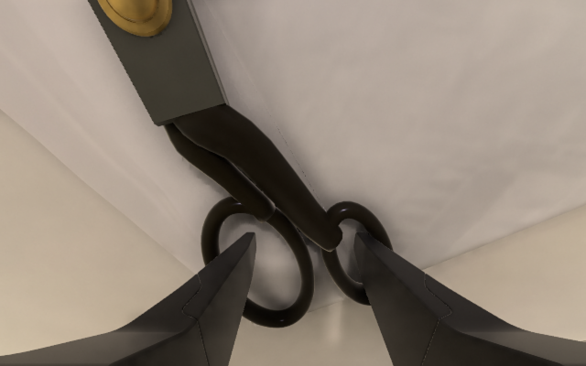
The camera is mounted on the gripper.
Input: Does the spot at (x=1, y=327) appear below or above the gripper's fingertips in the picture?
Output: below
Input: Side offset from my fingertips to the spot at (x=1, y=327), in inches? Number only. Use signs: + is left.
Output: 7.7
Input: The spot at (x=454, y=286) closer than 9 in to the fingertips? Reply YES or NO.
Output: YES
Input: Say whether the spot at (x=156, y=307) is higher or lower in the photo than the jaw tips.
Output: lower
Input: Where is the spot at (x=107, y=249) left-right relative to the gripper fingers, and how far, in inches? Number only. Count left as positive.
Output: 4.2
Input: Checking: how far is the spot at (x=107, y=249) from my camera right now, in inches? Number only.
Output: 4.3
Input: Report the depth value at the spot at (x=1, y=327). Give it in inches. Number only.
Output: 5.2
